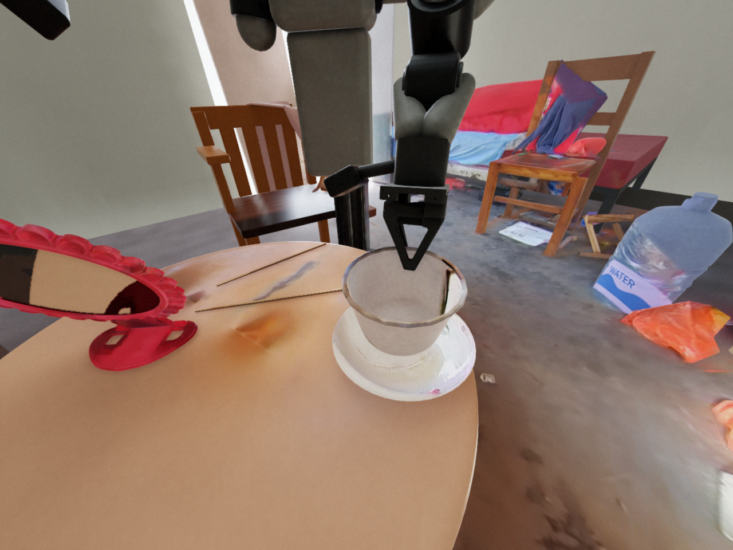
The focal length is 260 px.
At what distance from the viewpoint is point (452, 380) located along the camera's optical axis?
0.877ft

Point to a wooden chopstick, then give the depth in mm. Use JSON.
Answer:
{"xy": [208, 309], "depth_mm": 418}

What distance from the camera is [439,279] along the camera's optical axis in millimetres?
306

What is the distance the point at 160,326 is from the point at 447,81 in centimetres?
48.7

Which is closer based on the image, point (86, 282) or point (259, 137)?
point (86, 282)

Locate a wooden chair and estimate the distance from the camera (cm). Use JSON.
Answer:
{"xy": [509, 171], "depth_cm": 149.9}

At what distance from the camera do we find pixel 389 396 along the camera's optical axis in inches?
9.84

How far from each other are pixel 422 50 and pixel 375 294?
27.2cm

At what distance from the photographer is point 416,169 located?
25.9 cm

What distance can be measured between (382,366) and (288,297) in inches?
8.19

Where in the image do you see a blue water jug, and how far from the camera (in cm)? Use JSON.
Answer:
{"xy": [671, 236], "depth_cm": 90.7}

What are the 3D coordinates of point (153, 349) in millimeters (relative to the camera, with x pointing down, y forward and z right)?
(101, 350, -290)

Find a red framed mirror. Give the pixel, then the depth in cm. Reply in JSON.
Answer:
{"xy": [47, 277], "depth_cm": 25.2}

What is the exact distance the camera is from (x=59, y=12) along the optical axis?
0.184m

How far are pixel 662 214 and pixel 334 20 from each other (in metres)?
1.275

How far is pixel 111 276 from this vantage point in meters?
0.259

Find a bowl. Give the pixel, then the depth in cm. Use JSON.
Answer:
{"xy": [401, 314], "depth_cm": 32.9}

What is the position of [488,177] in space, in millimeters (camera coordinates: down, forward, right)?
(-605, 1593, 758)

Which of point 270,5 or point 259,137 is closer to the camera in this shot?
point 270,5

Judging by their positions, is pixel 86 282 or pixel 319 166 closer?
pixel 86 282

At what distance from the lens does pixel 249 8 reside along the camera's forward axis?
1.645 ft

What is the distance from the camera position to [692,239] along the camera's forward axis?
2.879 feet
